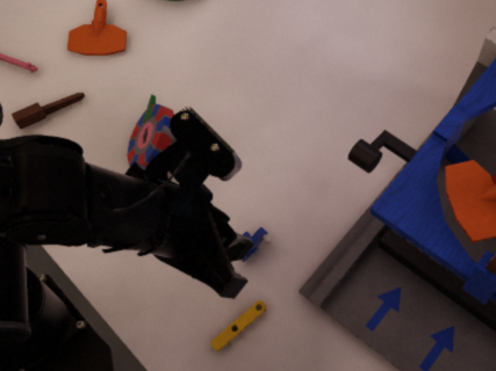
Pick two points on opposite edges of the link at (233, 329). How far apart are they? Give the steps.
Actual span: about 7.0 cm
Edge pixels: (213, 347), (263, 303)
Apparent span = sqrt((263 - 213)^2 + (347 - 303)^2) = 67 px
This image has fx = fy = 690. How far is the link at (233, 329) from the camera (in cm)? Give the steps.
Depth = focal length * actual span / apparent span = 690 * 7.0 / 67 = 72.1 cm
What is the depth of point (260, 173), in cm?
83.0
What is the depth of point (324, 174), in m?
0.830
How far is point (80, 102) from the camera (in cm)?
87.4
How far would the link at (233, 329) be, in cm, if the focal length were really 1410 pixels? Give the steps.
Depth = focal length * actual span / apparent span = 1410 * 7.0 / 67 = 147.3 cm
